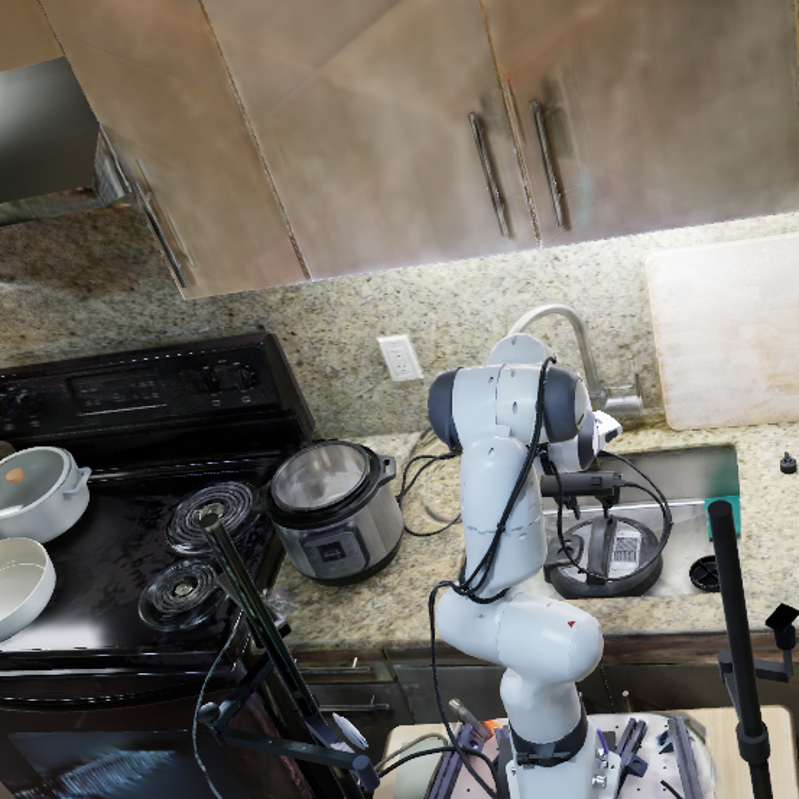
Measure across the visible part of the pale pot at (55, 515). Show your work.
True size ≈ 21.1 cm
Edge pixels: (13, 537), (84, 468)
Size in the image = √((84 − 13)² + (537 − 468)²) = 99 px
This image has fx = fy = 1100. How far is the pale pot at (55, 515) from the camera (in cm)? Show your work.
Depth = focal length × true size ÷ size in the image = 1100 × 21.1 ÷ 99 = 234.4 cm
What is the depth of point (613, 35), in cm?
151.9
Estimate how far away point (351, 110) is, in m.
1.675
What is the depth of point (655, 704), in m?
2.022
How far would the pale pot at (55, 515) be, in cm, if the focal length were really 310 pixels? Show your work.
Depth = focal length × true size ÷ size in the image = 310 × 21.1 ÷ 99 = 66.1 cm
